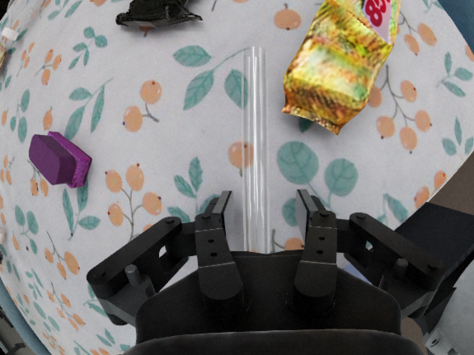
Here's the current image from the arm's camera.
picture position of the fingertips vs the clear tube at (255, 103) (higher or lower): Lower
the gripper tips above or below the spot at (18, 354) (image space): Above
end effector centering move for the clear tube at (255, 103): Left: 0.6 centimeters, then up: 6.8 centimeters
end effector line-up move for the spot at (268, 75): Right: 0.3 centimeters, then up: 9.2 centimeters
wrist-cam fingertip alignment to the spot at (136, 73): Left: 11.8 centimeters, then up: 10.2 centimeters
